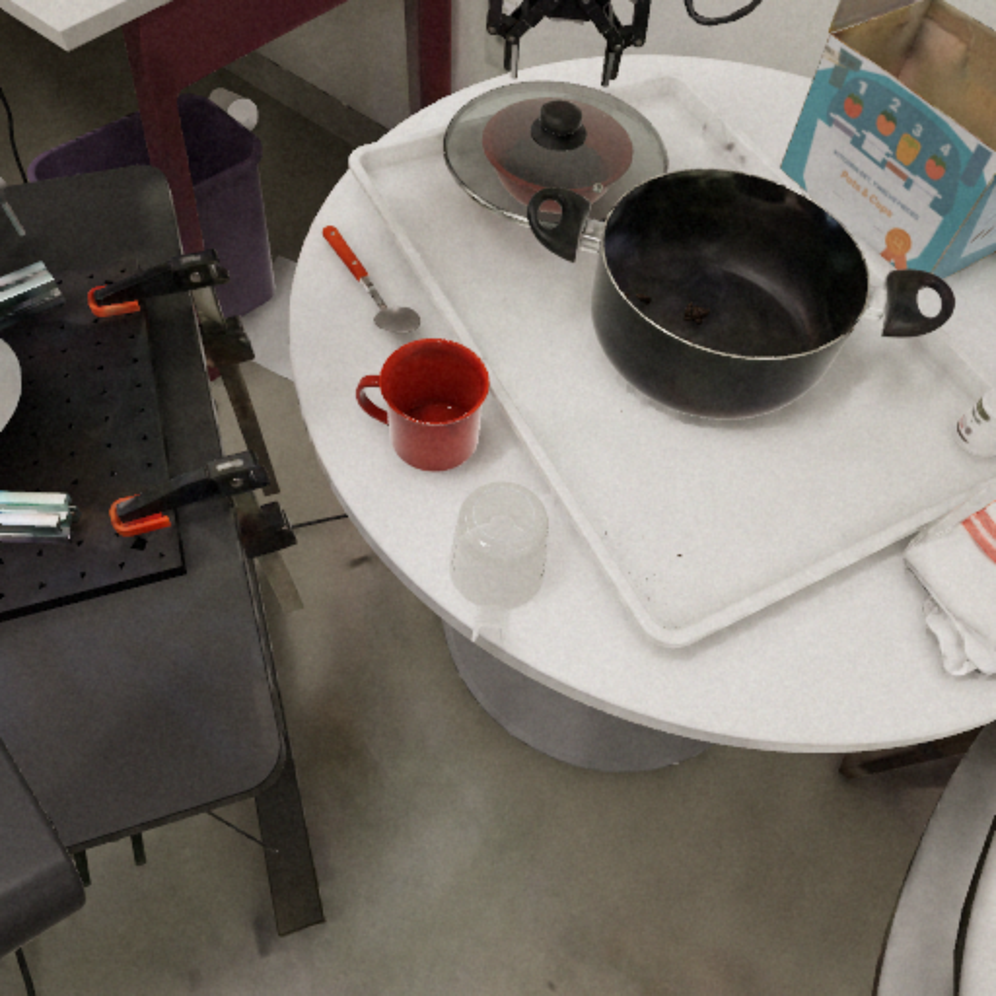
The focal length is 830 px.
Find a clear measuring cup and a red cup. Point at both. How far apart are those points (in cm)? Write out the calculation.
Clear measuring cup: pixel (497, 510), depth ~ 62.7 cm
Red cup: pixel (432, 393), depth ~ 76.5 cm
Offset across the image ~ 12.1 cm
Depth offset = 76.5 - 62.7 = 13.8 cm
Straight-line distance = sqrt(offset across the image**2 + depth offset**2) = sqrt(12.1**2 + 13.8**2) = 18.4 cm
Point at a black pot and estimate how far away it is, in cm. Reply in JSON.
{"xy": [794, 308], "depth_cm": 85.9}
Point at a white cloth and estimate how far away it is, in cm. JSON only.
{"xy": [958, 650], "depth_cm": 66.8}
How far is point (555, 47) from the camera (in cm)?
157.4
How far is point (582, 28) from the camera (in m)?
1.509
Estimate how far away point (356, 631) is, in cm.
145.4
